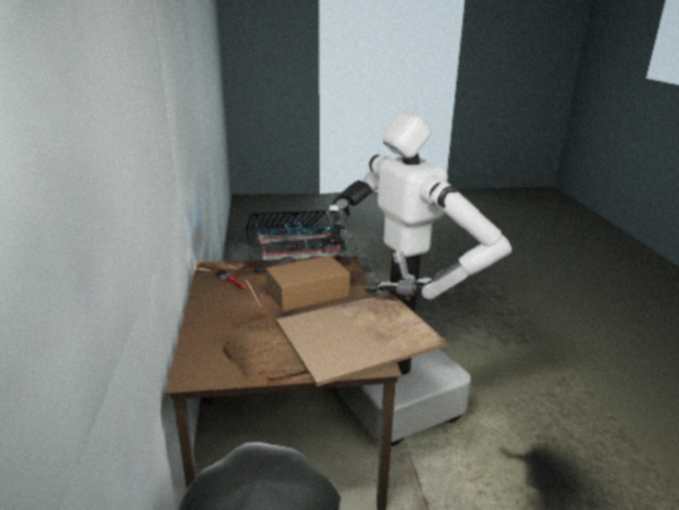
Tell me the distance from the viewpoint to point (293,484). 158 centimeters
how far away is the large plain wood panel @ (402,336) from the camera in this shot 202 centimeters
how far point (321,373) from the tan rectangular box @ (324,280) 51 centimeters
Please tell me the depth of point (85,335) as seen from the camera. 114 centimeters
